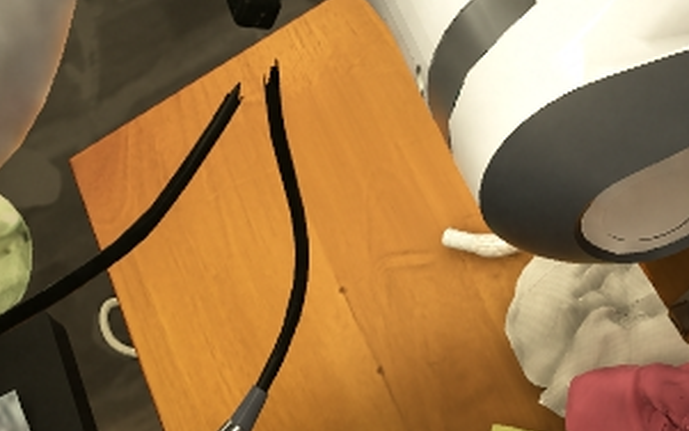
The camera's distance to the surface at 655,358 comes out to 84.2 cm.
The scene depth at the surface at 442,276 is 96.8 cm.
The camera's distance to the surface at 124,10 comes out to 248.8 cm.
Subtracting the depth of the surface at 104,264 from that of the surface at 346,308 gives 50.6 cm.
In camera coordinates, the surface at 74,333 has a depth of 221.1 cm.
In this image, the depth of the surface at 268,150 is roughly 107.3 cm.
